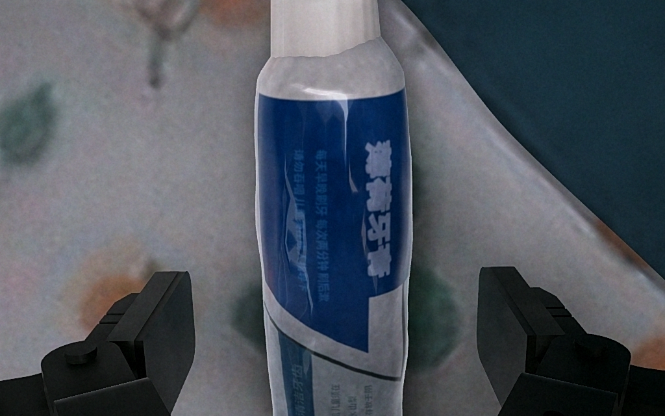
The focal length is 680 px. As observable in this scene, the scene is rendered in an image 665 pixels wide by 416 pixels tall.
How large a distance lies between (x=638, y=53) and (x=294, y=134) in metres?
0.10

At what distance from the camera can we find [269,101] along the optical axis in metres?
0.15

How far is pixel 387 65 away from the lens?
5.99 inches

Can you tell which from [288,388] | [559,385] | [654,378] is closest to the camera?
[559,385]

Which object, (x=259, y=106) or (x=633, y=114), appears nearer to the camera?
(x=259, y=106)

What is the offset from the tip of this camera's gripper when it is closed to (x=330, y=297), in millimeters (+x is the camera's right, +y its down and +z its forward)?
(-1, -2, 10)

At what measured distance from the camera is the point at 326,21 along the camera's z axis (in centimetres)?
14.6

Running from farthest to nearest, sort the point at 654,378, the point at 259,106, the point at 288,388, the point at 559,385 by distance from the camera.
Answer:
the point at 288,388
the point at 259,106
the point at 654,378
the point at 559,385

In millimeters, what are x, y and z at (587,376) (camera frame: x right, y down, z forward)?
(37, 25, 100)

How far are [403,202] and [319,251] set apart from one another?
0.076 feet

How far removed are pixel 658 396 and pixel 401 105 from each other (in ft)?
0.26

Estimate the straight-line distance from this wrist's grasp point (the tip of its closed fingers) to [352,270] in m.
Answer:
0.01

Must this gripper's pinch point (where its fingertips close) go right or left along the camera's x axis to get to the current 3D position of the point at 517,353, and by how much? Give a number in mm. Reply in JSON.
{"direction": "right", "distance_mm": 32}

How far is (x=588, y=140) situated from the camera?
18.9 cm

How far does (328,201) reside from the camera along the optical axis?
0.15 meters

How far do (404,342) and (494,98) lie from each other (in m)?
0.07

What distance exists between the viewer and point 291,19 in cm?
14.8

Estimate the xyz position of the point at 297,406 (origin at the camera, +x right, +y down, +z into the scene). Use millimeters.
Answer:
(-9, 53, 182)

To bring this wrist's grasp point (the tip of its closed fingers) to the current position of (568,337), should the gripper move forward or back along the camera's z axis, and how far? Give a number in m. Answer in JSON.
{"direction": "back", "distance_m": 0.041}

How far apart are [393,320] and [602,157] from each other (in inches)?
2.96

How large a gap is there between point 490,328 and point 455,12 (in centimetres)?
8.5

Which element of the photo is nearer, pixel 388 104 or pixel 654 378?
pixel 654 378

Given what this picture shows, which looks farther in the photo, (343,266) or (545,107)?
(545,107)

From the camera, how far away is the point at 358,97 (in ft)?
0.48

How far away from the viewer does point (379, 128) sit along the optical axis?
0.15m

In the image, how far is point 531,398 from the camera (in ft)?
0.28

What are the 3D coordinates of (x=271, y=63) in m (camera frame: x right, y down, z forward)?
(-0.014, -0.033, 0.155)
